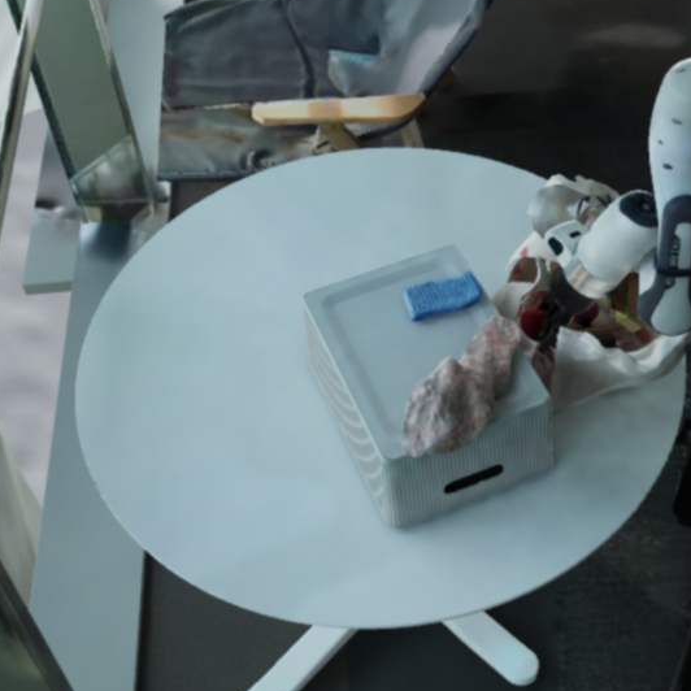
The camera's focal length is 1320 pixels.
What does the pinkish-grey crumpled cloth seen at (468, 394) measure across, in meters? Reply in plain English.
The estimated width of the pinkish-grey crumpled cloth seen at (468, 394) is 0.11 meters.
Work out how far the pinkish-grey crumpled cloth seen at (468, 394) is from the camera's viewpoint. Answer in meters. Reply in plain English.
The distance between the lens and the pinkish-grey crumpled cloth seen at (468, 394) is 1.86 meters.
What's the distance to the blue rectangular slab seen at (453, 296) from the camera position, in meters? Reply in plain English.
Seen from the camera, the blue rectangular slab seen at (453, 296) lies at a depth of 2.03 meters.
